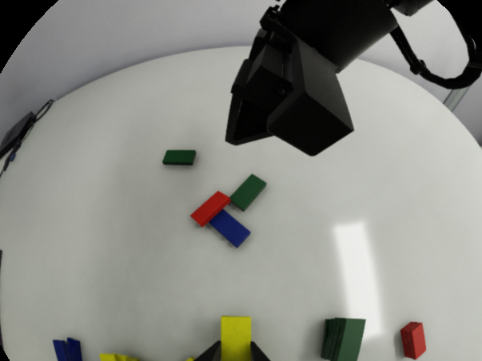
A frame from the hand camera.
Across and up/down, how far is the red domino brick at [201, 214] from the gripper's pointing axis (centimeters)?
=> 3.9 left, 8.6 up
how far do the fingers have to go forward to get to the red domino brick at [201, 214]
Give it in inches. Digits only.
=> 3.4
